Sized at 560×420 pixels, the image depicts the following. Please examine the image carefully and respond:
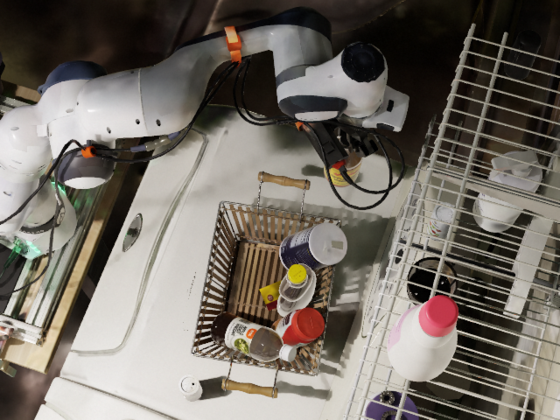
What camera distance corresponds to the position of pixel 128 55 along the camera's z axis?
11.078ft

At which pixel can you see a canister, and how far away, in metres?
[307, 243], 2.046 metres

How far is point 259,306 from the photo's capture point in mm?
2182

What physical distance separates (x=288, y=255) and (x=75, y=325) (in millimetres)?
1183

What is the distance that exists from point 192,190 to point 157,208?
0.290 feet

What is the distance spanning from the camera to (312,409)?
83.74 inches

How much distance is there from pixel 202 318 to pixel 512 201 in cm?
76.1

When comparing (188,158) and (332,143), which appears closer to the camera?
(332,143)

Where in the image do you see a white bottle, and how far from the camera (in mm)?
(408, 349), 1365 mm

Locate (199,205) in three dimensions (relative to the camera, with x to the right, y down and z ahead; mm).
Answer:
(-174, -10, 2260)

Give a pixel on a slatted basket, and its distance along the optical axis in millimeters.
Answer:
(247,281), 2200 millimeters

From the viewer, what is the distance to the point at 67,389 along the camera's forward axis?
2187 millimetres

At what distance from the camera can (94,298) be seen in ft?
7.460

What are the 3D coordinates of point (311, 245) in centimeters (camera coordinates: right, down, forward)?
(6.0, 6.9, 203.9)

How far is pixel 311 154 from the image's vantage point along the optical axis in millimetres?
2300

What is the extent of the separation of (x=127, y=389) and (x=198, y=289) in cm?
25.3

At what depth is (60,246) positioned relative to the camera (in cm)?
232.4

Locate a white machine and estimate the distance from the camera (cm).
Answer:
(97, 330), 222.8 cm

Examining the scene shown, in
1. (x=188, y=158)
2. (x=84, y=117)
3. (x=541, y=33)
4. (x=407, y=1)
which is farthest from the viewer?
(x=407, y=1)

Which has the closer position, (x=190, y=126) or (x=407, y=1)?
(x=190, y=126)

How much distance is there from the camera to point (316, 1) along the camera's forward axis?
11.291 feet
